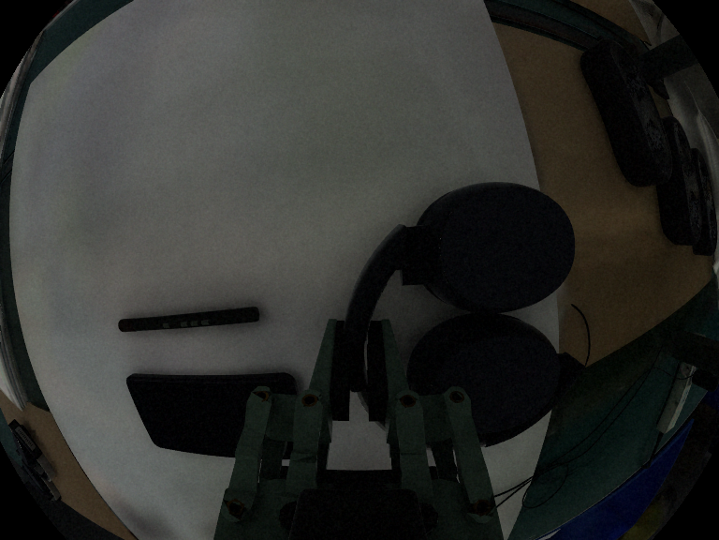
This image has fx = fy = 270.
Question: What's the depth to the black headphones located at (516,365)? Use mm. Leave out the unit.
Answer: 130

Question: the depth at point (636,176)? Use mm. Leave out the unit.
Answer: 166

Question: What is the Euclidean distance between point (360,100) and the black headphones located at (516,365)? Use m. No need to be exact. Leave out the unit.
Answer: 0.20

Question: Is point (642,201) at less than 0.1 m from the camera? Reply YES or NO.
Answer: NO

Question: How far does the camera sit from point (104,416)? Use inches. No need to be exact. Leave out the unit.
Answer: 7

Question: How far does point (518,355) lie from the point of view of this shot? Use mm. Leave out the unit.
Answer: 130

